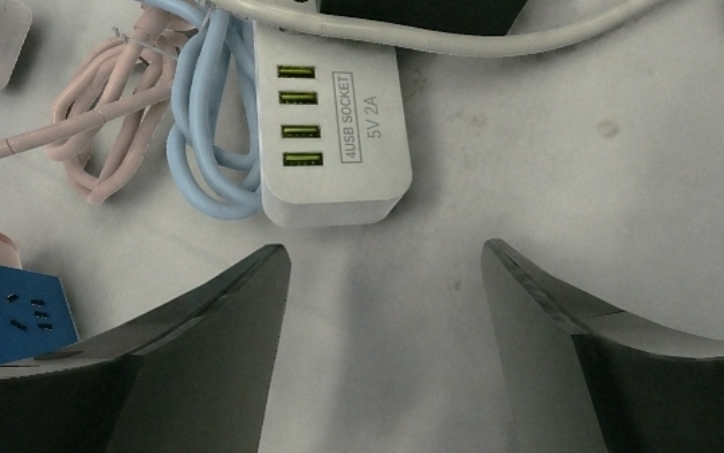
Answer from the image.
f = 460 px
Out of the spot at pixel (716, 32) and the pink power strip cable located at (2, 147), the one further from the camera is the pink power strip cable located at (2, 147).
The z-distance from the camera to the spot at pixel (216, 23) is 19.2 cm.
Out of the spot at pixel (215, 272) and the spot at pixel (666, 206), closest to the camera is the spot at pixel (666, 206).
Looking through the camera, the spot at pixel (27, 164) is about 29.8 cm away.
